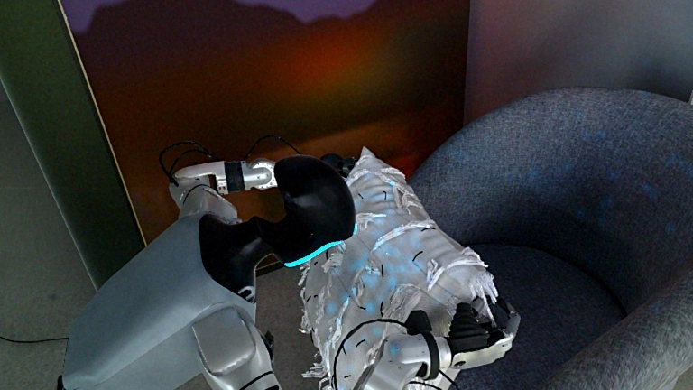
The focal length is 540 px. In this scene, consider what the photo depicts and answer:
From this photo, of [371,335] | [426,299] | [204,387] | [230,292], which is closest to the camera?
[230,292]

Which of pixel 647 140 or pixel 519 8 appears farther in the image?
pixel 519 8

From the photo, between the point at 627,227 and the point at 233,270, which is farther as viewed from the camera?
the point at 627,227

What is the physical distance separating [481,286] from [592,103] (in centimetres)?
66.1

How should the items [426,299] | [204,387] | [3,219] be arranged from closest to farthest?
[426,299]
[204,387]
[3,219]

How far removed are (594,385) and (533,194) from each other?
57.6 cm

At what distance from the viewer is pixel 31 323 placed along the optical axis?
179.9 cm

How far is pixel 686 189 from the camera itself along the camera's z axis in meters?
1.01

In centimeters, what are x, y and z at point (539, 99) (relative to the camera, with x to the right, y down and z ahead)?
(44.3, -21.9, 123.2)

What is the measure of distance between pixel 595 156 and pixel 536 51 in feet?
1.66

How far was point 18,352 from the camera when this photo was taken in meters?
1.70

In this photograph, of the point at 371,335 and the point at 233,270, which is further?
the point at 371,335

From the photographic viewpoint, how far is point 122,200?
1.54 meters

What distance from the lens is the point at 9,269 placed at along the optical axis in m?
2.04

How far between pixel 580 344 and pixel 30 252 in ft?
6.60

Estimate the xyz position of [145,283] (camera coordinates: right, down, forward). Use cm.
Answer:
(-27.9, 12.3, 74.4)

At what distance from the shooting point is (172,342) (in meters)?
0.69

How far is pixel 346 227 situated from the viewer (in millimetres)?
727

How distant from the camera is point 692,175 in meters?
1.00

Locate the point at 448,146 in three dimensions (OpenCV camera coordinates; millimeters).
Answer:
(244, -115, 1278)

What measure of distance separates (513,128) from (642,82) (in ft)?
1.13

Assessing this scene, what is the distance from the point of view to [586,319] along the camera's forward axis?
1136 millimetres

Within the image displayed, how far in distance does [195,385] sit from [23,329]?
0.68 meters
